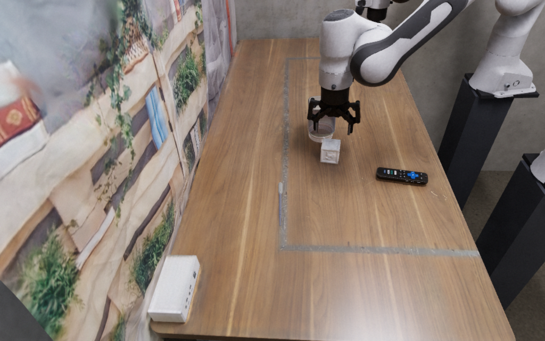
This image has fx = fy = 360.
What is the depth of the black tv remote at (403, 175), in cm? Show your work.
Actual size ≈ 14.0 cm
Endpoints: (376, 172), (427, 179)
Size in pixels = √((427 - 376)² + (179 - 172)²) = 51 px
Depth = focal length × actual size / size in pixels = 360 × 14.0 / 51 = 98.8 cm
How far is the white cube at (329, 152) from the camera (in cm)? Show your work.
Actual size ≈ 7.4 cm
Endpoints: (328, 163), (331, 139)
Size in pixels = √((331 - 328)² + (163 - 139)²) = 24 px
Depth = focal length × actual size / size in pixels = 360 × 7.4 / 24 = 111.0 cm
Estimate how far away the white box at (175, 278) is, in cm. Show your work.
Actual size ≈ 14.3 cm
Endpoints: (165, 321), (182, 255)
Size in pixels = √((182 - 165)² + (321 - 255)²) = 68 px
Depth = focal length × actual size / size in pixels = 360 × 14.3 / 68 = 75.7 cm
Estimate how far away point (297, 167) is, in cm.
109.4
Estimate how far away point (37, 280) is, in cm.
41.2
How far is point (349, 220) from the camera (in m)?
0.93
